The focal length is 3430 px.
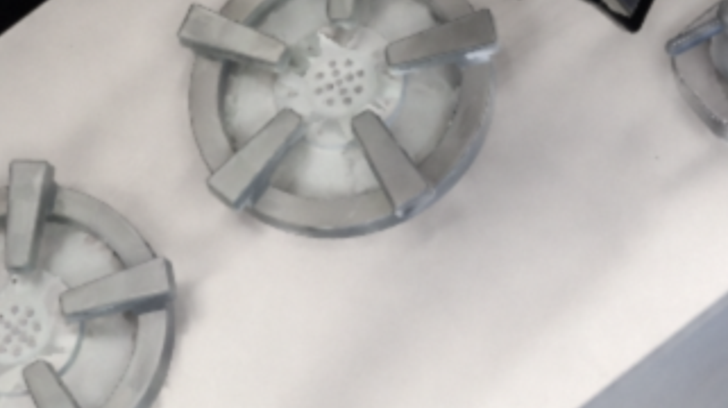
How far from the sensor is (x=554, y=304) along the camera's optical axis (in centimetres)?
139.9

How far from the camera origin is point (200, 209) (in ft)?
4.753

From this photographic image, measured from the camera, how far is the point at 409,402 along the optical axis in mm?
1397

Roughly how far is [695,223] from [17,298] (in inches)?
11.21

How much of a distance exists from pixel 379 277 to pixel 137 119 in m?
0.134

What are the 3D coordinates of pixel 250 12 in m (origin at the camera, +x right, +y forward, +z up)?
(-0.048, 1.466, 0.082)

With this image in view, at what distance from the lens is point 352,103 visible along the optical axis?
1.438 metres

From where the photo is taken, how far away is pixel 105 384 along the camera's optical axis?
142.5cm

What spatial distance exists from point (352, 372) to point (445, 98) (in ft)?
0.409

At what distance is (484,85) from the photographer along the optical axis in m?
1.430

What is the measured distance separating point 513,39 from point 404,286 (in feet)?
0.387

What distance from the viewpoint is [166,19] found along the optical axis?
1486 mm

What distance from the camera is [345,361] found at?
1409mm

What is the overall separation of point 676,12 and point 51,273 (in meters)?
0.285

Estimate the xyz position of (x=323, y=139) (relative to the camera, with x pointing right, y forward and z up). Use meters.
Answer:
(-0.017, 1.437, 0.027)

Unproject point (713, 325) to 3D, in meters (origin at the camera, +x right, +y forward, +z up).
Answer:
(0.145, 1.420, -0.050)

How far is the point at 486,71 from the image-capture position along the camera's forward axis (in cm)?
143.2
